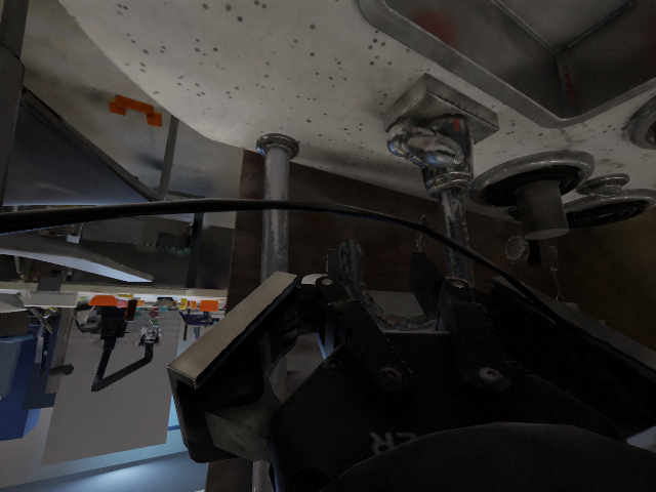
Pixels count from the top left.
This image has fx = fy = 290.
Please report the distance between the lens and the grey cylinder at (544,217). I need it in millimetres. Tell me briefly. Maybe 329 mm.
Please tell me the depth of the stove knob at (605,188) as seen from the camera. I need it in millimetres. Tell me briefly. 377 mm, roughly.
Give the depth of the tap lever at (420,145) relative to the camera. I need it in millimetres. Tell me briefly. Looks like 195 mm.
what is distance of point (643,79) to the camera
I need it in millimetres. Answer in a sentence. The camera is 226 mm from point (643,79).
